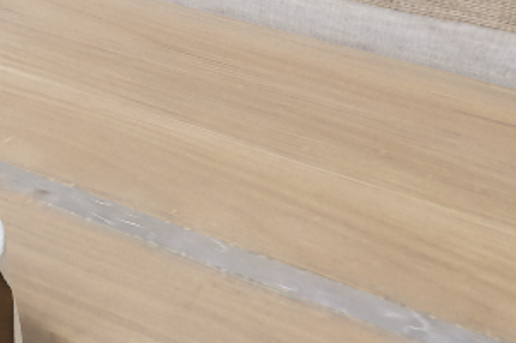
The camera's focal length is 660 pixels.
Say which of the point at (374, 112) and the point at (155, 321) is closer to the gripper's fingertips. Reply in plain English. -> Of the point at (374, 112) and the point at (155, 321), the one the claw is nearest to is the point at (155, 321).
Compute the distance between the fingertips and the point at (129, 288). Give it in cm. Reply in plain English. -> The Euclidean distance from the gripper fingertips to the point at (129, 288) is 23.8 cm.
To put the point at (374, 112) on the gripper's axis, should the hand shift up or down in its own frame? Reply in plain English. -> In the gripper's frame, pointing straight at the point at (374, 112) requires the gripper to move down.
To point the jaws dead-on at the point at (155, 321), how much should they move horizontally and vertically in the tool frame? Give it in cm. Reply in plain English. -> The alignment correction needed for the point at (155, 321) in the gripper's own frame is 2.6 cm to the left and 9.6 cm down.
